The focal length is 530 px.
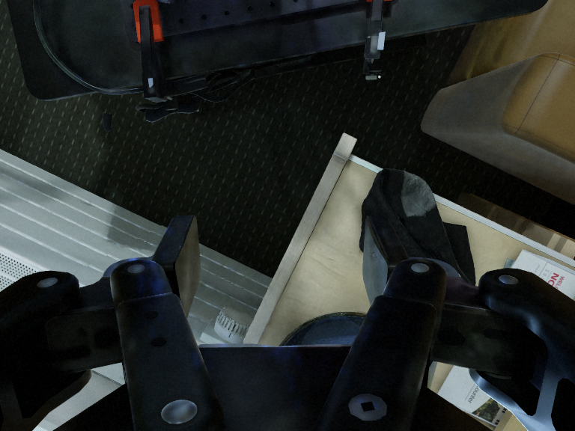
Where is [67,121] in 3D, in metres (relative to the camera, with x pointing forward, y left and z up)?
(1.380, 0.570, 0.244)

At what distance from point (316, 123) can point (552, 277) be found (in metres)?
0.793

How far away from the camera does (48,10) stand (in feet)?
1.983

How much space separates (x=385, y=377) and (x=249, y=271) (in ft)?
3.669

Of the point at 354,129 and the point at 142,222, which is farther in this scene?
the point at 354,129

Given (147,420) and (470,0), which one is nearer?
(147,420)

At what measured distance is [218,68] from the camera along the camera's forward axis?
1.971 ft

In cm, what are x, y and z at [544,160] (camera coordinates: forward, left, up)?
(72.8, -35.2, 7.5)

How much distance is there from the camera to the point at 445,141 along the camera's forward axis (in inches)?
46.51

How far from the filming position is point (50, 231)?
3.040 feet

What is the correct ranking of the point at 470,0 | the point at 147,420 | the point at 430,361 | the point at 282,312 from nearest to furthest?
the point at 147,420 < the point at 430,361 < the point at 470,0 < the point at 282,312

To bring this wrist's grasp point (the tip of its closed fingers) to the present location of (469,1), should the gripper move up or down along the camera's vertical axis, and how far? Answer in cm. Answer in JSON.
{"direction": "up", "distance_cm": 23.7}

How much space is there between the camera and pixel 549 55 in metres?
0.619

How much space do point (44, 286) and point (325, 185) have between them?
0.546 meters

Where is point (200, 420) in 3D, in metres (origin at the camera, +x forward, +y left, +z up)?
(0.071, 0.012, -0.027)

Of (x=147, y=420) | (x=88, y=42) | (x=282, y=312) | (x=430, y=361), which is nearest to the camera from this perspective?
(x=147, y=420)

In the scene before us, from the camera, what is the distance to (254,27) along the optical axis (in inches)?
23.25

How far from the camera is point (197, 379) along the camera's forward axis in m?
0.079

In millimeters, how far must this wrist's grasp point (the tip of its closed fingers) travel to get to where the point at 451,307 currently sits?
68

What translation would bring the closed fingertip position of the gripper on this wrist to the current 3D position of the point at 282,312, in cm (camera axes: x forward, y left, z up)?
(51.0, 0.4, -11.7)

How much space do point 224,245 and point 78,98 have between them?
53.5cm

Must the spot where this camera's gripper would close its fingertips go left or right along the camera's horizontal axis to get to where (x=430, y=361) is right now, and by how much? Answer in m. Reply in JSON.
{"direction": "right", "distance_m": 0.036}

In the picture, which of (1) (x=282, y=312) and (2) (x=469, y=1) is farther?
(1) (x=282, y=312)

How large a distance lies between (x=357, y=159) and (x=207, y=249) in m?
0.634

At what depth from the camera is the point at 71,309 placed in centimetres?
11.8

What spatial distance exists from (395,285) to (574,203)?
122.2 cm

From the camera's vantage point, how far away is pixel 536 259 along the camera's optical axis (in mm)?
631
